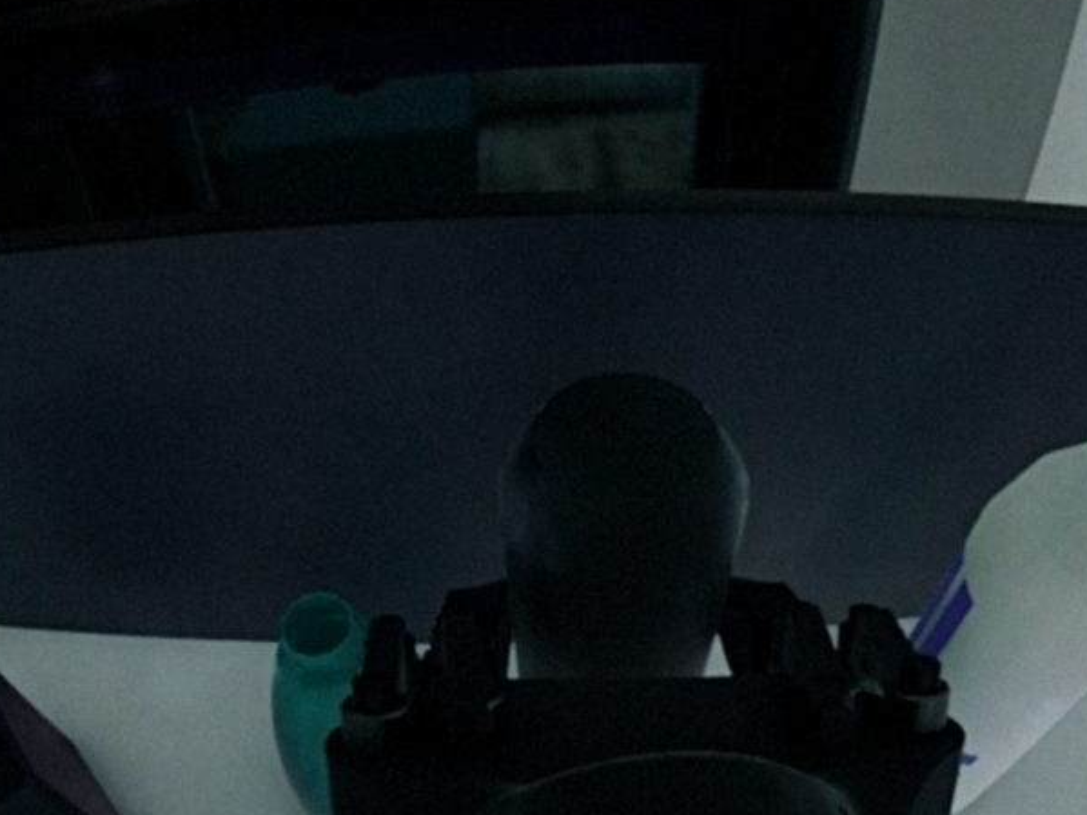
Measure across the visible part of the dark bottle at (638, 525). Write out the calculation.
Real span ≈ 4.8 cm
Edges: (500, 525), (743, 525)
Apparent span = 743 - 500 = 243 px
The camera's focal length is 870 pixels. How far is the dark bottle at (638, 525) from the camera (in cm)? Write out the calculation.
Depth = focal length * real span / apparent span = 870 * 4.8 / 243 = 17.2 cm
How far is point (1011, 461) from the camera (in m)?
0.31
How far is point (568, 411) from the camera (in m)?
0.17
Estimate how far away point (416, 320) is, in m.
0.26
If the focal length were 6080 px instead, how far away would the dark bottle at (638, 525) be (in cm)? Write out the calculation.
Depth = focal length * real span / apparent span = 6080 * 4.8 / 243 = 120.1 cm
